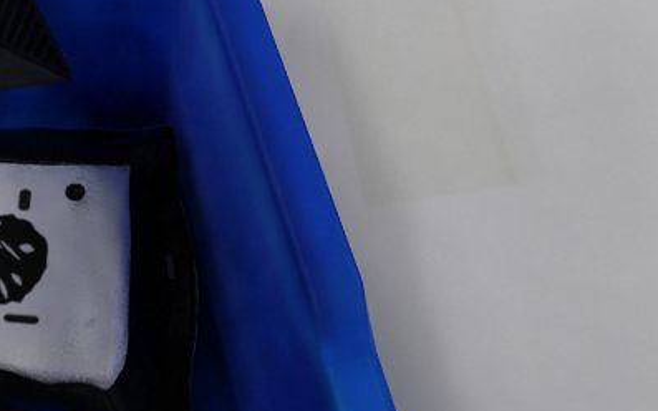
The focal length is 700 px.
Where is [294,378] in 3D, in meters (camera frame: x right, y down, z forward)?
(-0.008, 0.036, 0.149)

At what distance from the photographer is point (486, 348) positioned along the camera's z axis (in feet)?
0.699

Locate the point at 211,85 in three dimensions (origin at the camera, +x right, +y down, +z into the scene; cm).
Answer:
(-2.8, -2.8, 16.2)

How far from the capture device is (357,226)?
221 millimetres

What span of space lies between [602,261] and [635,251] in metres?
0.011

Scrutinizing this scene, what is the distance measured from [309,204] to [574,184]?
4.96 inches

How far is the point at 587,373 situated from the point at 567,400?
1.0 centimetres

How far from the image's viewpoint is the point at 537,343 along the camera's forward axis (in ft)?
0.706

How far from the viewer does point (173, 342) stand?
18.6 cm

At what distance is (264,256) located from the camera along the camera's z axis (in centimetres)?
15.1

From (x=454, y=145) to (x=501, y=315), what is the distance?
5.6 centimetres

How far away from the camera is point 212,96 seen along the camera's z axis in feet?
0.534

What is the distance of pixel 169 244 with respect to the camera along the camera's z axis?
0.635 ft

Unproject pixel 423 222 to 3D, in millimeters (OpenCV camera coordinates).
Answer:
(29, 5, 223)

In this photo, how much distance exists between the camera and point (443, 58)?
24.3 cm

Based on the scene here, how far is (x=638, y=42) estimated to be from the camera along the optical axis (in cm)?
25.3
